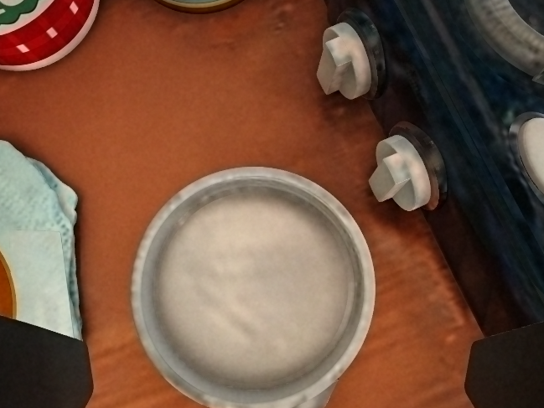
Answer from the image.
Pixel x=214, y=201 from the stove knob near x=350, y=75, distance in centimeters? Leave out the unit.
7.4
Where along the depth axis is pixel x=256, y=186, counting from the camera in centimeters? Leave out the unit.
13.5
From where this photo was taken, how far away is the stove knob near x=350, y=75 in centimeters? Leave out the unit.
16.6
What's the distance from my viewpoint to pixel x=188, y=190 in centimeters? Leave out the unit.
12.4
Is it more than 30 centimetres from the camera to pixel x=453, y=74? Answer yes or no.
No
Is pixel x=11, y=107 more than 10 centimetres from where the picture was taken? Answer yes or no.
Yes
